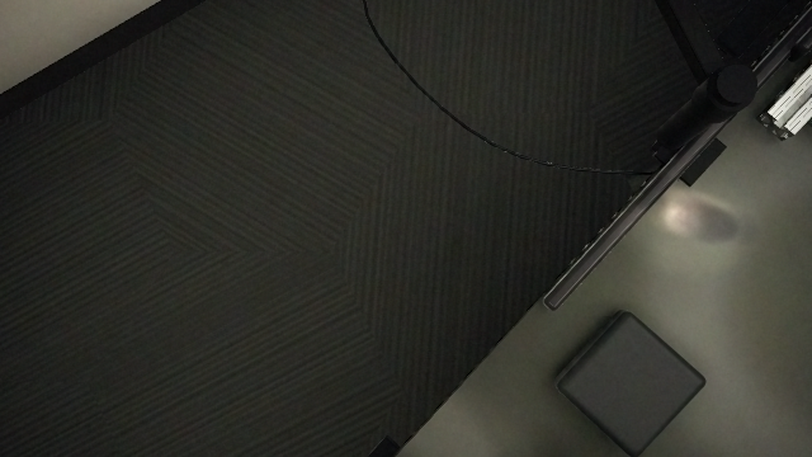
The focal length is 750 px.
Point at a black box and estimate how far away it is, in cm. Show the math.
Pixel: (613, 386)
Opposite edges: (587, 343), (671, 421)
Span in the image = sqrt((671 - 587)^2 + (421 - 343)^2) = 115 px
Real span: about 11.5 cm
Depth = focal length * real span / span in the image = 750 * 11.5 / 115 = 75.0 cm
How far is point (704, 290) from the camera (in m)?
0.829
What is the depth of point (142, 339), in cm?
175.8
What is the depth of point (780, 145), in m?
0.829
